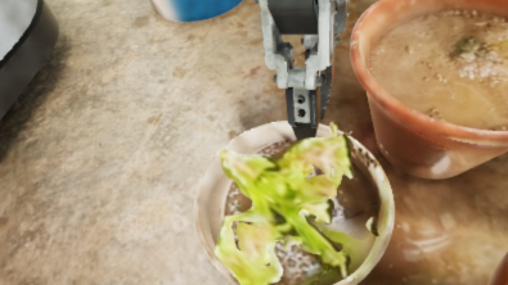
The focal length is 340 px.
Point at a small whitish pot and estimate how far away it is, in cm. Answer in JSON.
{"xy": [264, 189], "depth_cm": 19.3}
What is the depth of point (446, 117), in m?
0.279
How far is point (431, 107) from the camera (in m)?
0.287
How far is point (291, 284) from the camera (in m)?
0.227
